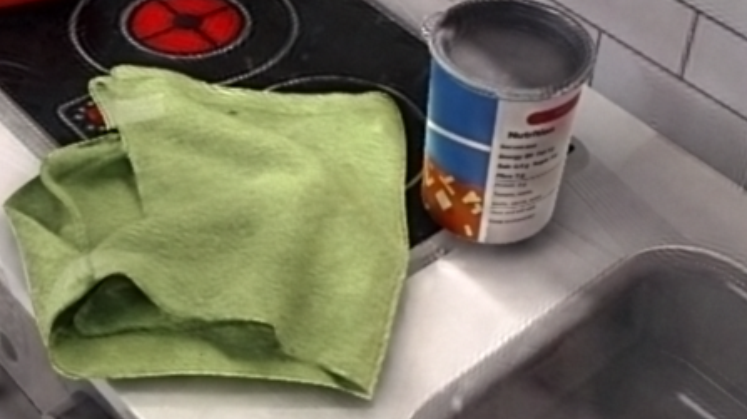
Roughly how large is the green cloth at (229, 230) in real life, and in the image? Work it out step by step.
True span ≈ 15.6 cm
Edges: (6, 215), (407, 242)
Span in the image = sqrt((407 - 6)^2 + (242 - 215)^2) = 402 px
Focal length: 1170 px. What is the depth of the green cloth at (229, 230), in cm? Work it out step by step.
Distance = focal length * true span / span in the image = 1170 * 15.6 / 402 = 45.4 cm
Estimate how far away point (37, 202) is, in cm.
47.1
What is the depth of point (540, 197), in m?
0.478
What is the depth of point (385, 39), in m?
0.587
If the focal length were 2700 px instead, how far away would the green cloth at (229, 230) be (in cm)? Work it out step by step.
Distance = focal length * true span / span in the image = 2700 * 15.6 / 402 = 104.8 cm
